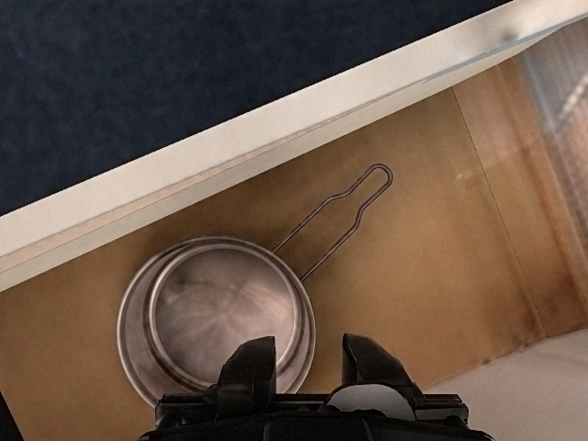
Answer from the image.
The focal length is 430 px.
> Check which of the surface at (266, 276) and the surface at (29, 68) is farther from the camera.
surface at (29, 68)
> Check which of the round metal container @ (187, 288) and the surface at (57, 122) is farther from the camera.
surface at (57, 122)
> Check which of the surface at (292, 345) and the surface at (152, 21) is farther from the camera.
surface at (152, 21)
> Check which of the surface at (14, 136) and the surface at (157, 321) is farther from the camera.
surface at (14, 136)
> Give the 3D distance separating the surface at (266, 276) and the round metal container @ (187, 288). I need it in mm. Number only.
44
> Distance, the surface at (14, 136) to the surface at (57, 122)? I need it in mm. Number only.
71
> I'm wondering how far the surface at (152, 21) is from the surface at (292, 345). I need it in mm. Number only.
606
